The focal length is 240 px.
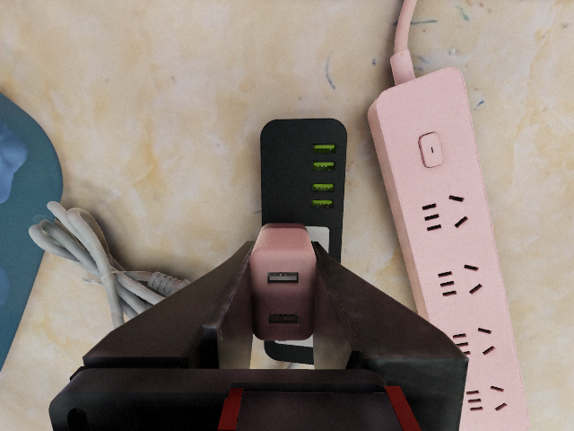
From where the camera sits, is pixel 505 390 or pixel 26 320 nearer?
pixel 505 390

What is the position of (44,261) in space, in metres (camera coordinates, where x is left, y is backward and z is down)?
(0.221, -0.221, 0.042)

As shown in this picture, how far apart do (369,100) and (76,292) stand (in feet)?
0.962

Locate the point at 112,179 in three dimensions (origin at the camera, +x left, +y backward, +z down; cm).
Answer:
(13.9, -19.4, -2.9)

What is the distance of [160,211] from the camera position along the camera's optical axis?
194mm

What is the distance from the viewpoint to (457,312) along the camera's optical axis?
147 mm

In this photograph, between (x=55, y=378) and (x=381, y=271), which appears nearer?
(x=381, y=271)

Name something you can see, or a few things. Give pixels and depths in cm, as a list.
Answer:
- bundled grey cable (129, 295): 17.8 cm
- pink plug (287, 295): 9.6 cm
- pink power strip (434, 109): 12.7 cm

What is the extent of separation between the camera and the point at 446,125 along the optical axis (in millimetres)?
127

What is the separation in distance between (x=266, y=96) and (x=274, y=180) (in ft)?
0.210

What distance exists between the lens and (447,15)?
0.464 ft

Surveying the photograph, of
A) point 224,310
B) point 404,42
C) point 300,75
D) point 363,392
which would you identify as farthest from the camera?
point 300,75

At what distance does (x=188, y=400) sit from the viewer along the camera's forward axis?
4.1 cm

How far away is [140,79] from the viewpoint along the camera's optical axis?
0.573 feet

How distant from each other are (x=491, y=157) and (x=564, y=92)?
0.161 feet

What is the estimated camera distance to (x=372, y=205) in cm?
16.9

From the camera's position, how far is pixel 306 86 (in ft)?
0.525

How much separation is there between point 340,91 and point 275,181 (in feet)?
0.245
